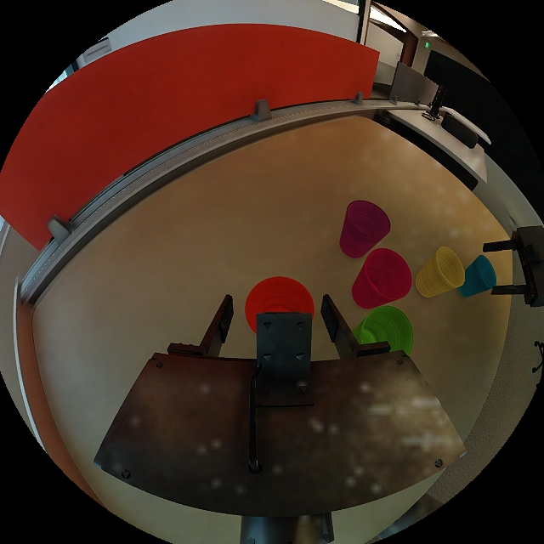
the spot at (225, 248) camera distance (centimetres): 34.3
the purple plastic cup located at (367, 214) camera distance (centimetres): 30.7
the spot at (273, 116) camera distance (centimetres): 52.6
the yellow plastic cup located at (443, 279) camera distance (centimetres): 23.2
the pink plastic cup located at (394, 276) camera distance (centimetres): 26.3
